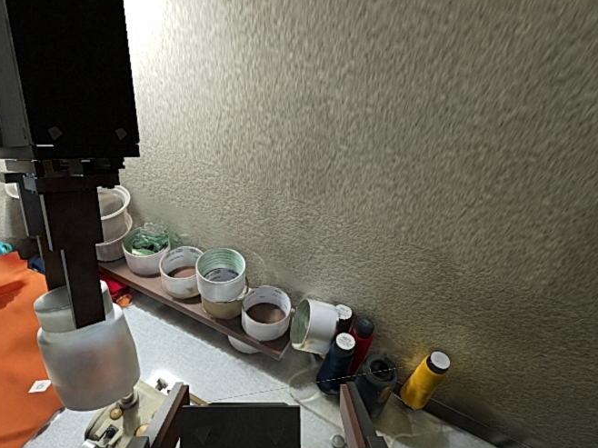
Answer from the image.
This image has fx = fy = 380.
Query: Please estimate the fingertips' distance from the white tape core near 313,320. Give it in mm. Digits only.
Result: 397
Query: Determine if the end effector, advanced 500 millimetres along its pointing direction, would still be short of the navy thread cone near 343,344.
Result: no
Query: Distance from the jaw tips to the small container near 88,359 along the approach axis (mm)? Digits only.
Result: 38
Query: How far should the hand move laterally to line up with the navy thread cone near 343,344 (mm)? Digits only. Use signs: + is right.
Result: 97
Query: sideways + vertical offset from gripper axis to the small container near 88,359
Give it in mm. Digits only. Positive means right and down.
Result: -106, -2
